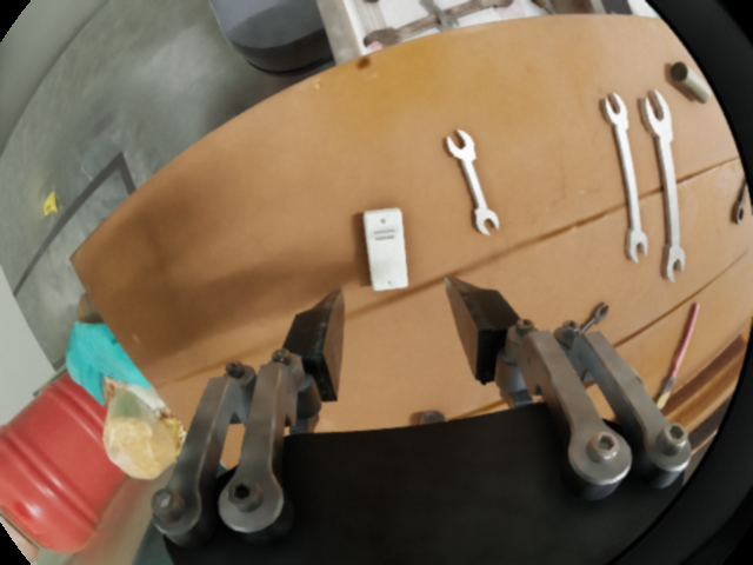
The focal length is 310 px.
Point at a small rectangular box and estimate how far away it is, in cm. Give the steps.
Pixel: (390, 257)
Edge pixels: (381, 209), (390, 289)
Apparent size = √((390 - 381)² + (289 - 209)²) = 81 px
True size ≈ 4.8 cm
Depth = focal length · true size / apparent size = 310 · 4.8 / 81 = 18.4 cm
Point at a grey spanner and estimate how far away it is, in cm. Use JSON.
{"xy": [671, 199], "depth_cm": 16.9}
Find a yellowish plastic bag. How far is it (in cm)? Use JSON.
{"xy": [128, 438], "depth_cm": 23.5}
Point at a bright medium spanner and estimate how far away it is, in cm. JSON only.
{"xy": [618, 119], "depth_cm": 15.0}
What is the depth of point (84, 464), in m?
0.319
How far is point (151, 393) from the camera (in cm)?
31.0
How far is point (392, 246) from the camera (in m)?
0.177
